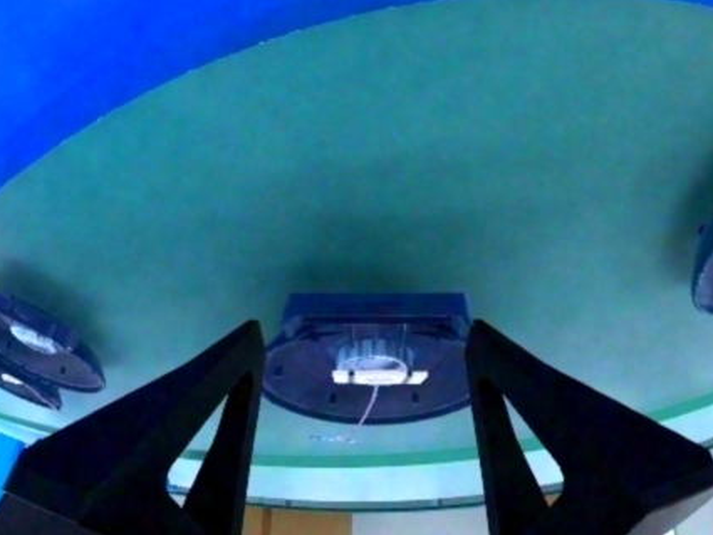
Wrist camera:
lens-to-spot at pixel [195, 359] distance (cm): 7.6
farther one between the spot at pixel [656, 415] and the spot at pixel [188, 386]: spot at pixel [656, 415]
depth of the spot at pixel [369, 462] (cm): 37.8
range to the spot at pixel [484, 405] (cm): 9.2
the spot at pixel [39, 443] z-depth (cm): 4.0
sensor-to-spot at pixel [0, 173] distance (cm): 6.8
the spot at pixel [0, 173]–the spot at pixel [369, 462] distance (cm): 40.6
